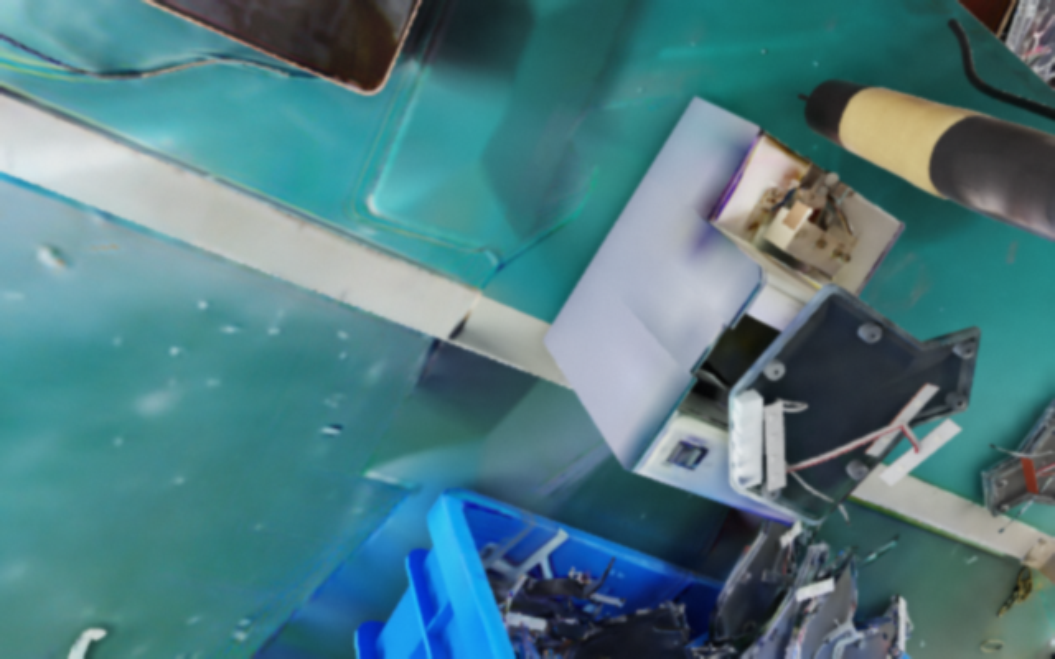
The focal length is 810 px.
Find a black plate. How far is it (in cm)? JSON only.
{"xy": [836, 419], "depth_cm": 44.4}
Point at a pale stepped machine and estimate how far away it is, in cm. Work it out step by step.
Location: (759, 218)
Endpoints: (652, 477), (777, 138)
Apparent size = √((777 − 652)² + (477 − 138)²) = 361 px
Real size ≈ 19.3 cm
Distance from the camera = focal length × real size ÷ apparent size = 810 × 19.3 ÷ 361 = 43.3 cm
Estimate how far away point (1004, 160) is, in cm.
33.4
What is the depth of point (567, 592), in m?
0.59
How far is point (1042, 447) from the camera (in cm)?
74.0
